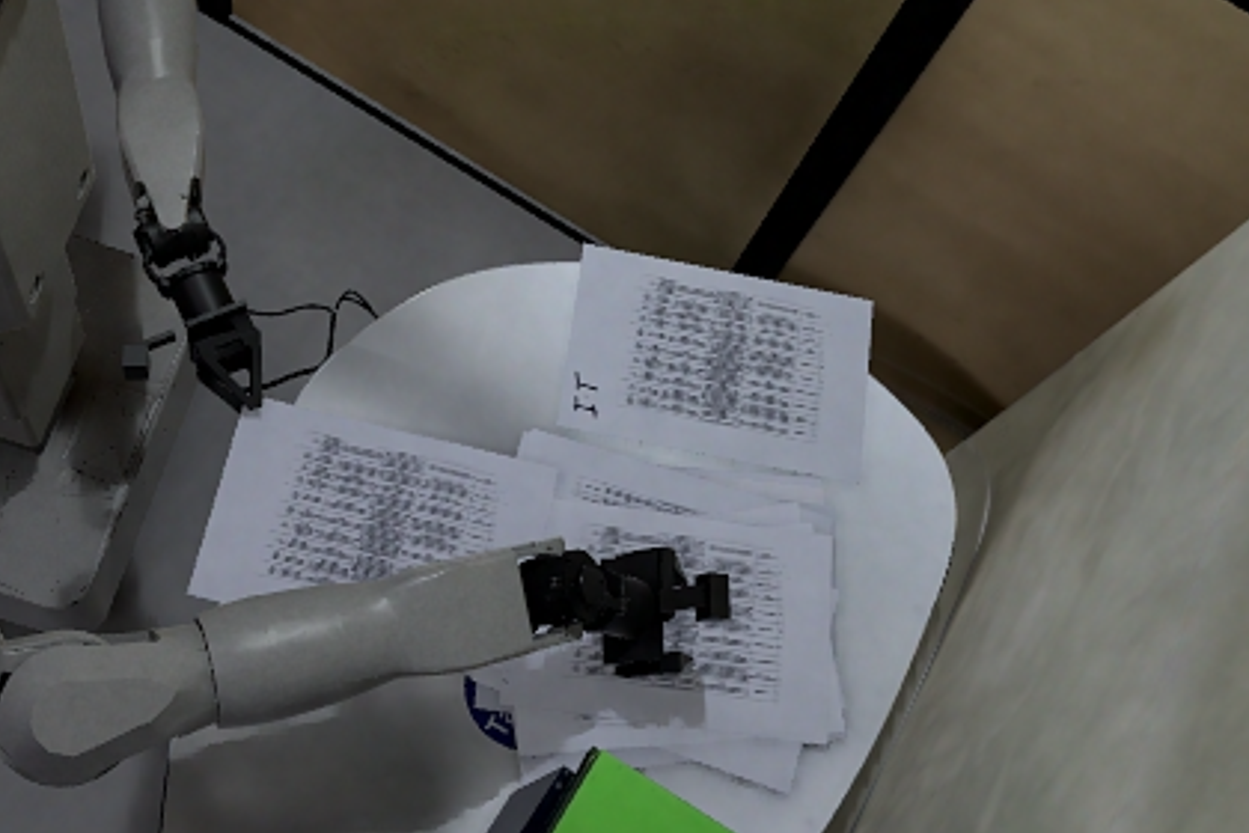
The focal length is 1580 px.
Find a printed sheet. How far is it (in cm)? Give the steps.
Position in the image: (703, 349)
Endpoints: (571, 334), (864, 391)
Apparent size = sqrt((864 - 571)^2 + (391 - 334)^2) = 298 px
Actual size ≈ 32.6 cm
Distance from the camera = focal length * actual size / apparent size = 1580 * 32.6 / 298 = 172.8 cm
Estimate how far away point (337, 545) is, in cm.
158.3
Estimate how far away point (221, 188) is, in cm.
251.6
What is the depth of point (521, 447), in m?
1.65
